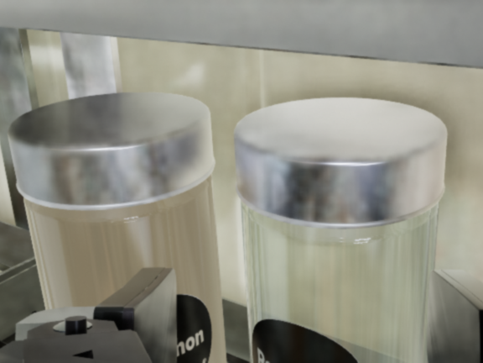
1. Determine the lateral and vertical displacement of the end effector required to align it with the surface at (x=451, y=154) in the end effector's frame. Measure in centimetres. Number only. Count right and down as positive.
+3.7, -3.4
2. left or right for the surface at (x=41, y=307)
left
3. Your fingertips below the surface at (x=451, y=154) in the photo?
yes
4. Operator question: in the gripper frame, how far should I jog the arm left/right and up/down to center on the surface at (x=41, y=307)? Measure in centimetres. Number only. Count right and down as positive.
-9.7, +2.6
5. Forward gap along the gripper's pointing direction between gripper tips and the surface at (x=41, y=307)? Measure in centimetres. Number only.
10.0
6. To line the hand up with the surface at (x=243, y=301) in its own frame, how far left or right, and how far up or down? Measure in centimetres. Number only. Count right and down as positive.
-1.8, +1.6
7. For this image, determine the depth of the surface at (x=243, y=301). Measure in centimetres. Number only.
21.1
